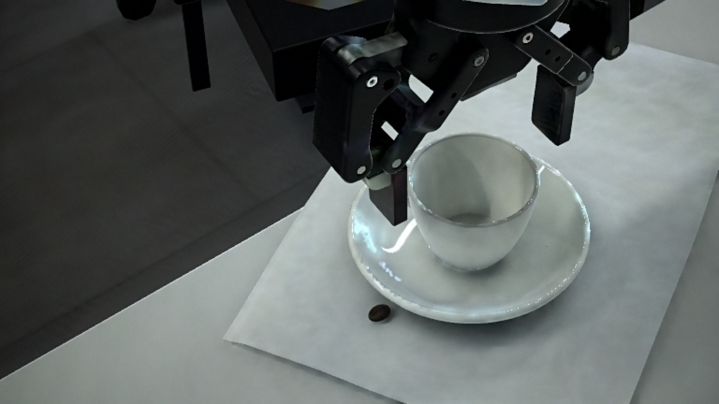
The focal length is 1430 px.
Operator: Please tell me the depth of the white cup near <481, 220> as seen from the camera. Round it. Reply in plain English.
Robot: The white cup near <481, 220> sits about 71 cm away.
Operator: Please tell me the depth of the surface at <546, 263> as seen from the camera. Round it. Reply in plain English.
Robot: The surface at <546, 263> sits about 70 cm away.
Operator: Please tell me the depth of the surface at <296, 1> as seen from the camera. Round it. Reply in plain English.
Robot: The surface at <296, 1> sits about 110 cm away.
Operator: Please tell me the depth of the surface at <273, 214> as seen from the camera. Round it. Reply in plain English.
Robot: The surface at <273, 214> sits about 190 cm away.
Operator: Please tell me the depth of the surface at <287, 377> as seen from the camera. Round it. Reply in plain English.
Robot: The surface at <287, 377> sits about 67 cm away.
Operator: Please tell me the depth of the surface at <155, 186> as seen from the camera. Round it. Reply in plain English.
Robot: The surface at <155, 186> sits about 194 cm away.
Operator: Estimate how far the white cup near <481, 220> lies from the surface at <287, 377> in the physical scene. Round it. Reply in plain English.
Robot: 13 cm
